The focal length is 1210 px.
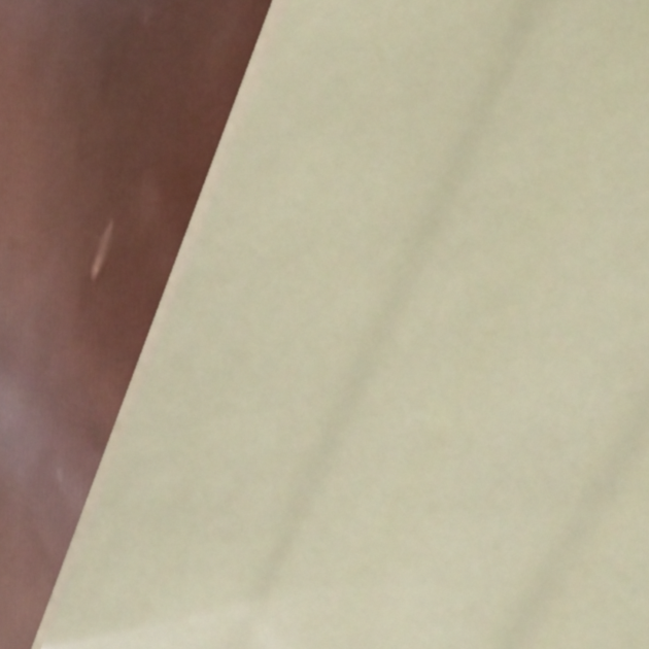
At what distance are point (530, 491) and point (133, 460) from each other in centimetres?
5.0

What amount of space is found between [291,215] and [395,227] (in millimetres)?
13

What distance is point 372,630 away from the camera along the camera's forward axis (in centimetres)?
9.9

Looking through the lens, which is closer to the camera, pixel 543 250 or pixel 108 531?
pixel 543 250

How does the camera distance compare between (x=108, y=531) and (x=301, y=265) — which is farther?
(x=108, y=531)

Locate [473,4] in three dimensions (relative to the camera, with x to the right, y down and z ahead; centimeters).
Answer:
(1.1, -2.4, 9.1)

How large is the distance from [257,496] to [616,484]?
38 millimetres

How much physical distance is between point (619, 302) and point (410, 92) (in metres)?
0.03

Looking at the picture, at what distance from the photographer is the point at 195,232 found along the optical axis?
11.6 cm

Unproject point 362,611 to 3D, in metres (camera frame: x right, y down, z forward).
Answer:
(0.003, 0.024, 0.100)

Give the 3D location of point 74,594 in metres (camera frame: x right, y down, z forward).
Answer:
(-0.027, 0.030, 0.132)

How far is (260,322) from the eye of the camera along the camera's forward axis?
0.358 feet

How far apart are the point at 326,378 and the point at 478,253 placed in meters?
0.02

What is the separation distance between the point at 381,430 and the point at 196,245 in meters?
0.03

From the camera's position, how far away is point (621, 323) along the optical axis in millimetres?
82

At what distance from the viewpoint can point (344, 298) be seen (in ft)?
0.33

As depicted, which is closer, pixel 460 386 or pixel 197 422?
pixel 460 386

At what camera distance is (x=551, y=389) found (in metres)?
0.09

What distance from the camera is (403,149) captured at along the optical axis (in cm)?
9.6

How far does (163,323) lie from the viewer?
120 mm

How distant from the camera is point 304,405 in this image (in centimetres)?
10.5
